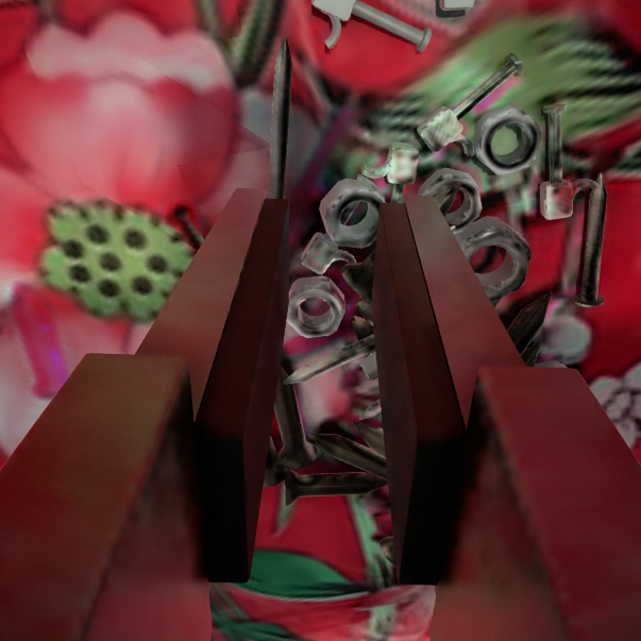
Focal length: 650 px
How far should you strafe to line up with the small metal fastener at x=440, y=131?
right: 0.016 meters
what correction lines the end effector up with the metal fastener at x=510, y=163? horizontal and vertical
right: 0.027 meters; up: 0.006 meters
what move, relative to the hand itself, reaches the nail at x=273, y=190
left: 0.009 meters; up: 0.001 meters; forward: 0.022 meters
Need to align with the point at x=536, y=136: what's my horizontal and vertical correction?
right: 0.031 meters; up: 0.010 meters
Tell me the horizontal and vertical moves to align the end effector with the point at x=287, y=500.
left: 0.010 meters; down: 0.061 meters
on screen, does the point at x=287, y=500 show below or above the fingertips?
below
